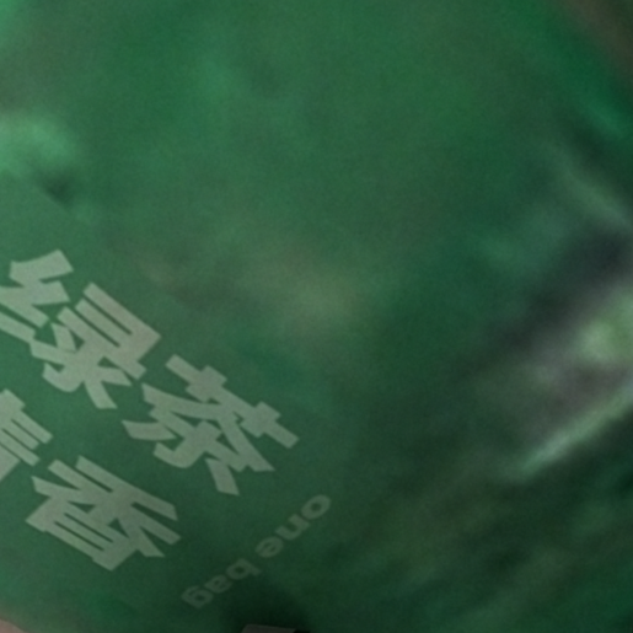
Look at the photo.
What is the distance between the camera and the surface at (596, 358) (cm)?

Roughly 9.3 centimeters.

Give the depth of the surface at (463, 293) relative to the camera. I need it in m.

0.091 meters, roughly.

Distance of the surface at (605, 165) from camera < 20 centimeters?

Yes

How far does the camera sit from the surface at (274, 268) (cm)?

It's about 9.0 centimeters away.

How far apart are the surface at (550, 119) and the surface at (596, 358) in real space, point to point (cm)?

Looks like 2.2 centimeters.

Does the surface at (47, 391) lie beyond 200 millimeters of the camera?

No

